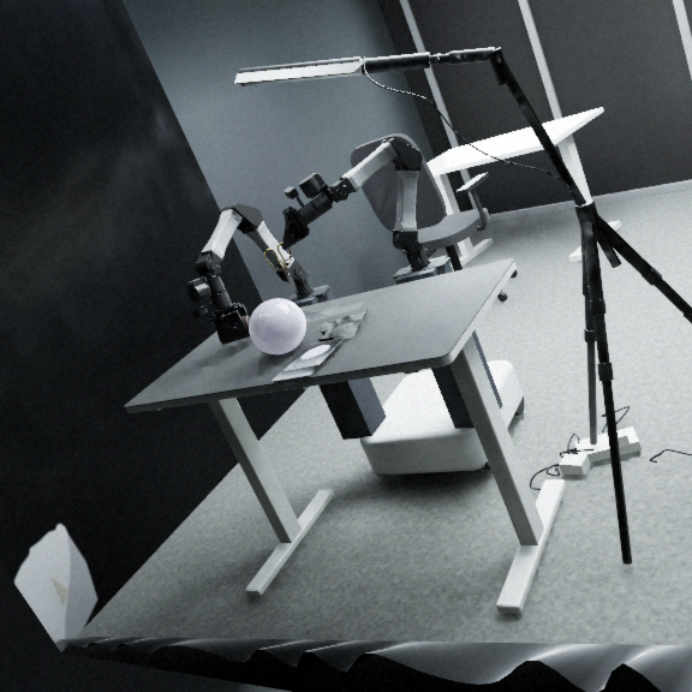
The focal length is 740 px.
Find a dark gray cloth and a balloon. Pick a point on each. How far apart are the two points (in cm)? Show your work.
Dark gray cloth: pixel (342, 328), depth ≈ 213.9 cm
Balloon: pixel (281, 321), depth ≈ 215.1 cm
Difference across the image ≈ 18.0 cm
Depth difference = 215.1 - 213.9 = 1.2 cm
Total distance = sqrt(difference across the image^2 + depth difference^2) = sqrt(18.0^2 + 1.2^2) = 18.0 cm
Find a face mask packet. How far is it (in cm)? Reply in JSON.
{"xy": [312, 355], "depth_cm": 206.4}
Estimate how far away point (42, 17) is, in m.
3.179
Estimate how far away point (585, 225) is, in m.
2.030
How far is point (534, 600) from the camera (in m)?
2.071
